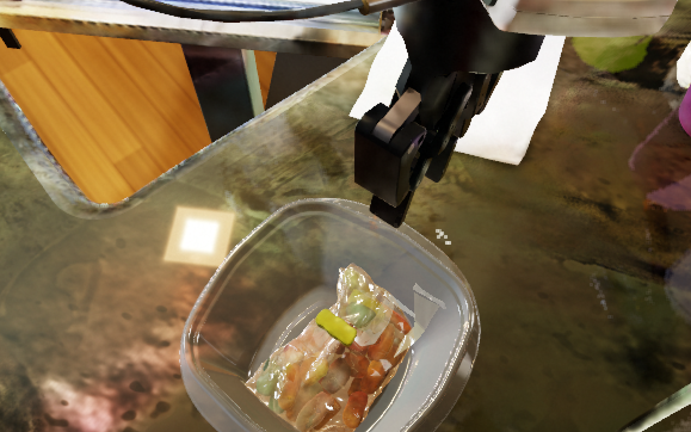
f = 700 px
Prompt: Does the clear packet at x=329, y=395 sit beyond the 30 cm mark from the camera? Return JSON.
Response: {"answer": true}

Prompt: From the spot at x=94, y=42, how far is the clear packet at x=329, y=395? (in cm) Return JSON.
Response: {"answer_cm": 161.3}

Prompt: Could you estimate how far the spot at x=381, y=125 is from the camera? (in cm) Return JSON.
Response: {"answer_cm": 32.2}

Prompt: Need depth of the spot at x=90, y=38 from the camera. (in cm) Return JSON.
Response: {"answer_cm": 183.4}

